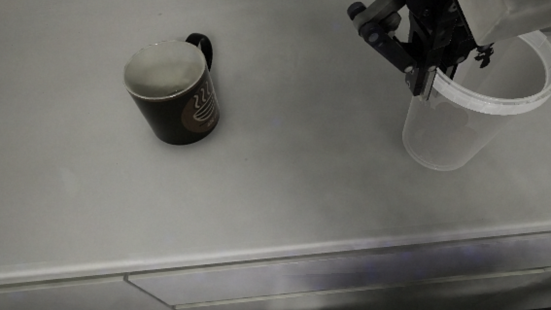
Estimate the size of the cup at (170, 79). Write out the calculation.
Actual size ~ 12.4 cm
Endpoints: (161, 42), (188, 144)
Apparent size = sqrt((188 - 161)**2 + (144 - 42)**2) = 106 px
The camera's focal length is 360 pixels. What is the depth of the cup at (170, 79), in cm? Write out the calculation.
Depth = focal length * actual size / apparent size = 360 * 12.4 / 106 = 42.1 cm
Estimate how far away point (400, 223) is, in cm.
37.7
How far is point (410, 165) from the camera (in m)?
0.42
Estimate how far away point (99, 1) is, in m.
0.62
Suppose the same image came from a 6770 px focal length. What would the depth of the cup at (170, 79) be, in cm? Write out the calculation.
Depth = focal length * actual size / apparent size = 6770 * 12.4 / 106 = 792.0 cm
